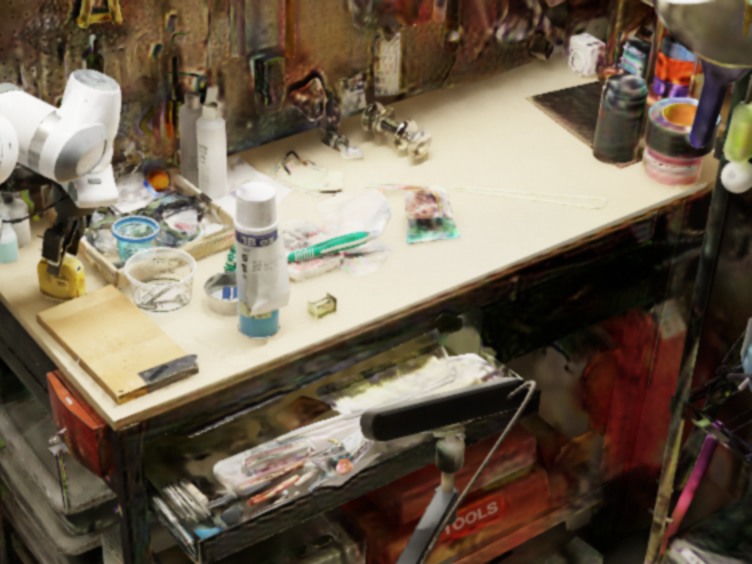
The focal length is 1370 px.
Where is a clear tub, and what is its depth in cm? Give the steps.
Pixel: (179, 262)
Opposite edges: (129, 281), (193, 281)
Span in pixels = 193 - 129 = 64 px
Actual span ~ 10.2 cm
Depth = focal length * actual span / span in pixels = 1370 * 10.2 / 64 = 218.3 cm
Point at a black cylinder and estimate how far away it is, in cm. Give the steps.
Pixel: (623, 138)
Opposite edges: (613, 165), (628, 74)
Span in pixels = sqrt((628 - 613)**2 + (165 - 74)**2) = 92 px
Actual span ~ 17.2 cm
Depth = focal length * actual span / span in pixels = 1370 * 17.2 / 92 = 256.1 cm
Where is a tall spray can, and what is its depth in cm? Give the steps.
Pixel: (258, 319)
Opposite edges: (237, 284), (289, 282)
Span in pixels = sqrt((289 - 237)**2 + (284 - 282)**2) = 52 px
Actual span ~ 8.2 cm
Depth = focal length * actual span / span in pixels = 1370 * 8.2 / 52 = 216.0 cm
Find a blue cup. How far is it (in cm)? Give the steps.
Pixel: (138, 235)
Opposite edges: (117, 241), (158, 229)
Span in pixels = sqrt((158 - 117)**2 + (241 - 229)**2) = 43 px
Actual span ~ 7.3 cm
Depth = focal length * actual span / span in pixels = 1370 * 7.3 / 43 = 232.6 cm
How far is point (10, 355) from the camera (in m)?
2.417
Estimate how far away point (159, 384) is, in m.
2.054
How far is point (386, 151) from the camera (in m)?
2.677
